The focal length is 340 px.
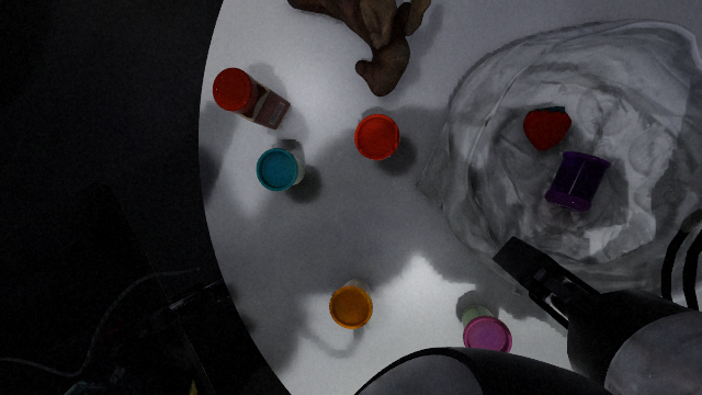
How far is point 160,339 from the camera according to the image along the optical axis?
0.40m

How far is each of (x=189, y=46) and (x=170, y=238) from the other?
71.6 cm

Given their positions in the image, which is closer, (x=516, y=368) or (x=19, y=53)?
(x=516, y=368)

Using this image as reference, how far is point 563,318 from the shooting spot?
0.809ft

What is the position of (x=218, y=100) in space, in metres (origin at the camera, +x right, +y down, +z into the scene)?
(-0.136, -0.100, 0.349)

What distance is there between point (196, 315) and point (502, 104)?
1293mm

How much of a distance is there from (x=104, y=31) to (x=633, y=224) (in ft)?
5.53

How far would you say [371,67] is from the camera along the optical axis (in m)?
0.39

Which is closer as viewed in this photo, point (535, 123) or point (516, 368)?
point (516, 368)

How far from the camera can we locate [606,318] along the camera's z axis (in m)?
0.18

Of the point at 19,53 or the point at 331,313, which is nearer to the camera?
the point at 331,313

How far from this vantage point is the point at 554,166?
1.301 ft

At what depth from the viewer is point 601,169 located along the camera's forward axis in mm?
355

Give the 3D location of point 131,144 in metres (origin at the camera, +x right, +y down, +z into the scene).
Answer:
(-0.840, -0.203, 1.294)

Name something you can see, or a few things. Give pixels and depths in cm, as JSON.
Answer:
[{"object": "red strawberry", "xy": [546, 124], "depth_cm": 36.0}, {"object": "red cap spice bottle", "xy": [269, 105], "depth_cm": 39.2}, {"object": "purple cylinder", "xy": [580, 179], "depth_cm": 35.7}]

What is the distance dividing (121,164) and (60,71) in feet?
1.45

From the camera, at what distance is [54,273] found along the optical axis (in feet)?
1.39

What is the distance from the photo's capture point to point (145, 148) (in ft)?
4.22
